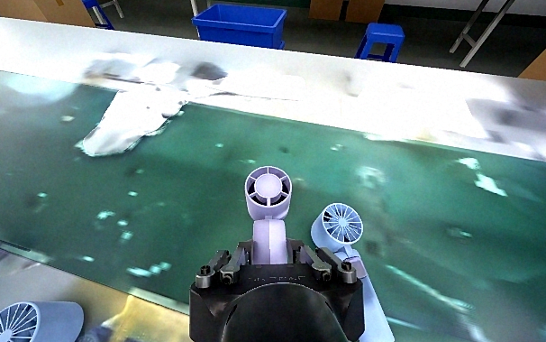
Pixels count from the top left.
Input: How far off is the surface at (150, 153) from whoever took this picture?
Options: 0.403 meters | 0.768 meters
Output: 0.403 meters
Input: How far off is the fan located at (268, 239) from whoever took this picture?
Options: 0.623 meters | 0.115 meters | 0.355 meters | 0.202 meters
Output: 0.202 meters
Input: How far off is the surface at (307, 123) from whoever took this picture?
Options: 0.261 meters | 0.479 meters | 0.142 meters
Output: 0.479 meters
